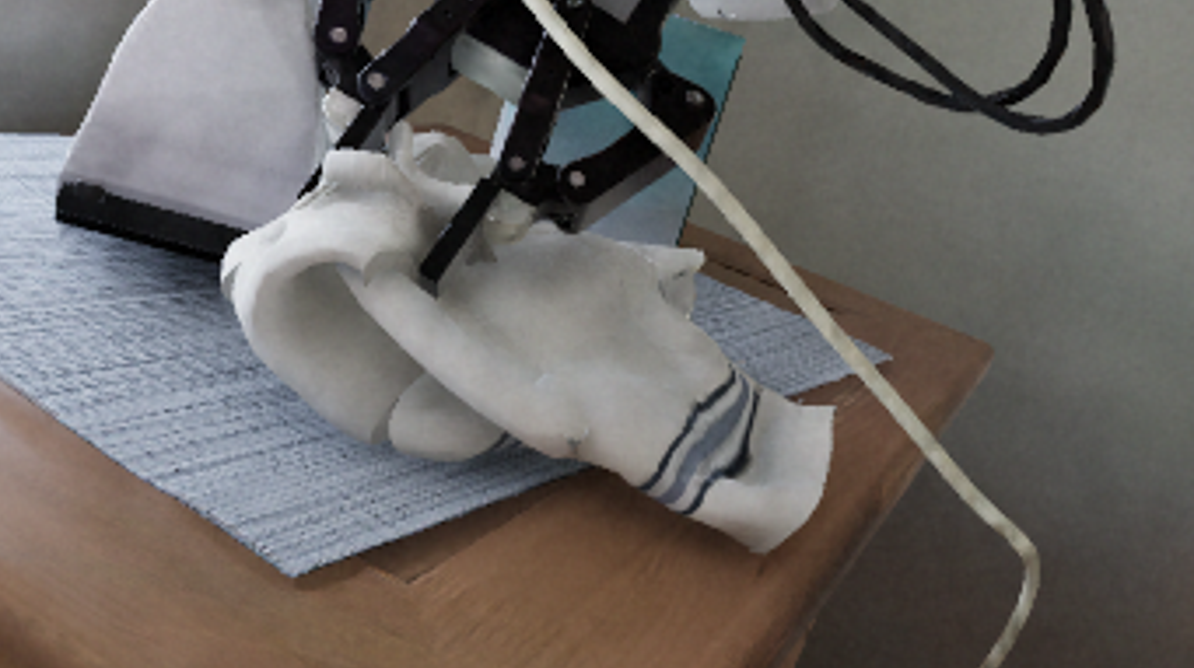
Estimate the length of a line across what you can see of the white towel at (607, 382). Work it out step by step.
Actual size ≈ 19.8 cm
Edge pixels: (266, 224), (822, 482)
Size in the image = √((822 − 266)² + (482 − 224)²) = 613 px
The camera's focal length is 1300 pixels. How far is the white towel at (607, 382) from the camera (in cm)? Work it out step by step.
Depth = focal length × actual size / size in the image = 1300 × 19.8 / 613 = 42.0 cm
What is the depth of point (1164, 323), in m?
1.014
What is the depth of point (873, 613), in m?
1.160
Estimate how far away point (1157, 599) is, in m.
1.054
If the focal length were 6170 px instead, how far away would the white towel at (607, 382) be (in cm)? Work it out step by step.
Depth = focal length × actual size / size in the image = 6170 × 19.8 / 613 = 199.3 cm
